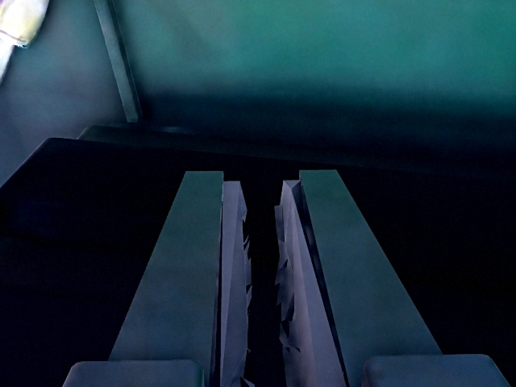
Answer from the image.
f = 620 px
TCP advance needed to reach the gray rectangular rod ... 0.165 m.
gap fingertips the point at 239,162 ... 0.123 m.
finger alignment to the point at 452,330 ... Right 0.049 m, then down 0.057 m.
the point at 468,59 distance from fingertips ... 0.169 m.
gripper advance to level with the point at 452,330 ... 0.057 m.
the gray rectangular rod side relative to gripper (left/right) ... Left.
